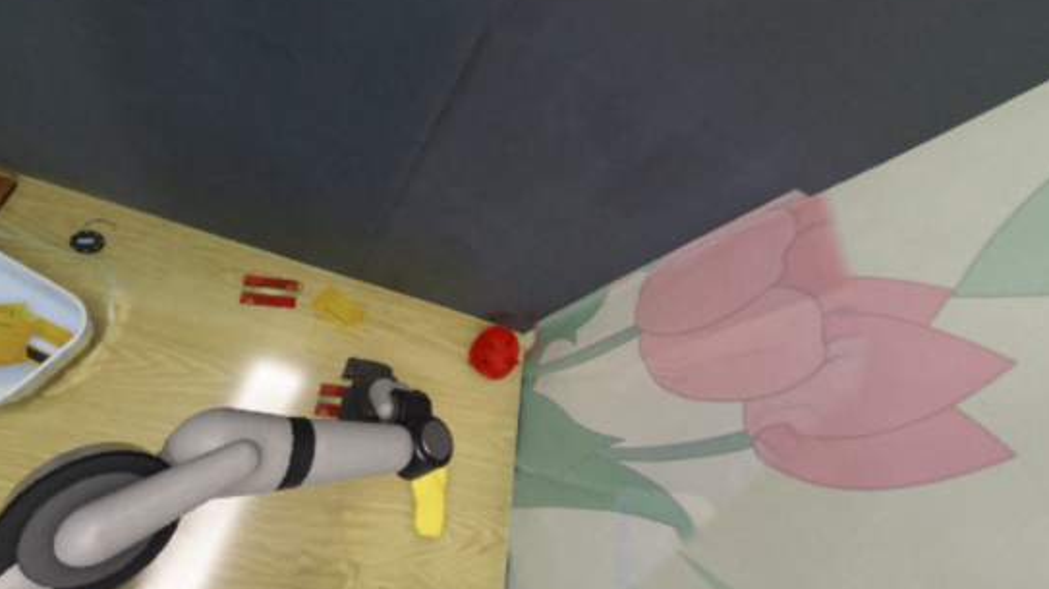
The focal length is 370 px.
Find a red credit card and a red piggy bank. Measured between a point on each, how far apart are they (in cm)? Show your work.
Red credit card: pixel (257, 288), depth ≈ 66.1 cm
Red piggy bank: pixel (491, 350), depth ≈ 73.9 cm
Gap in the image plane ≈ 43.7 cm
Depth gap = 73.9 - 66.1 = 7.8 cm
Straight-line distance = sqrt(gap in the image plane^2 + depth gap^2) = sqrt(43.7^2 + 7.8^2) = 44.4 cm
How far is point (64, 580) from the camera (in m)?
0.22
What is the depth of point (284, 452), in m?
0.32
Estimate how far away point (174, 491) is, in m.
0.25
